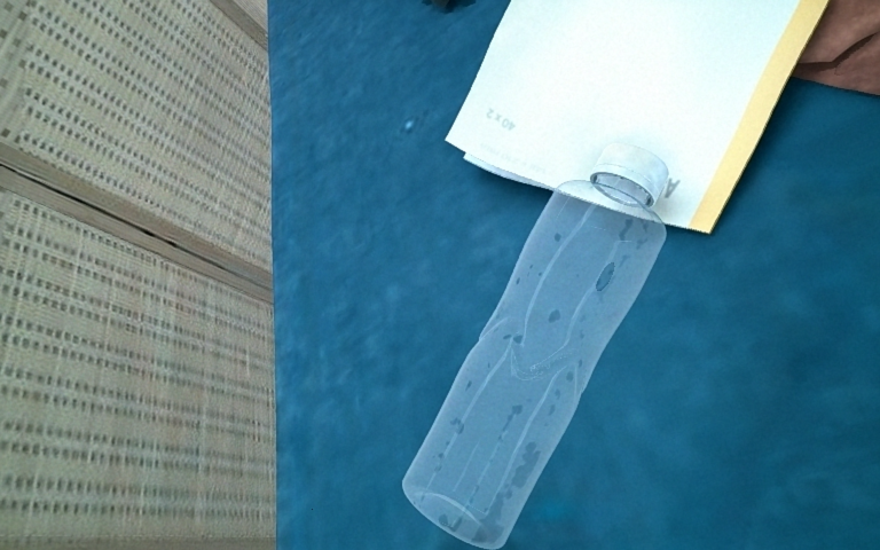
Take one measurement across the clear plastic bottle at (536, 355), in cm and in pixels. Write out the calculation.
True size ≈ 16.7 cm
Edge pixels: (446, 531), (627, 179)
Apparent size = √((627 − 446)² + (531 − 179)²) = 396 px
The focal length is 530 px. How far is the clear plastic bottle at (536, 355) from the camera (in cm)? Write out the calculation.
Depth = focal length × true size ÷ apparent size = 530 × 16.7 ÷ 396 = 22.4 cm
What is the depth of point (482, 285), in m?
0.306
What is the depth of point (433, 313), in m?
0.318
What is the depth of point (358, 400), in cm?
32.3
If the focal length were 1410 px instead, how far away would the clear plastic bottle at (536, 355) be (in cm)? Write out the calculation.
Depth = focal length × true size ÷ apparent size = 1410 × 16.7 ÷ 396 = 59.5 cm
